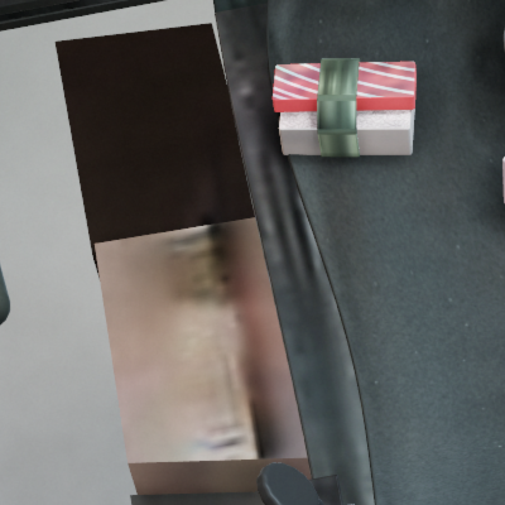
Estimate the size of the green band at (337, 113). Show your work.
Actual size ~ 5.2 cm
Edge pixels: (337, 156), (339, 58)
Apparent size = sqrt((339 - 337)**2 + (156 - 58)**2) = 98 px
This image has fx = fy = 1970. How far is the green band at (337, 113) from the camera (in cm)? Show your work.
Distance = focal length * actual size / apparent size = 1970 * 5.2 / 98 = 104.5 cm
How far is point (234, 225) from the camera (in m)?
1.421
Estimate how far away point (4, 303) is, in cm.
108.2
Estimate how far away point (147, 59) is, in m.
1.561
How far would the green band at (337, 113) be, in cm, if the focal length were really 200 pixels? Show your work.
Distance = focal length * actual size / apparent size = 200 * 5.2 / 98 = 10.6 cm
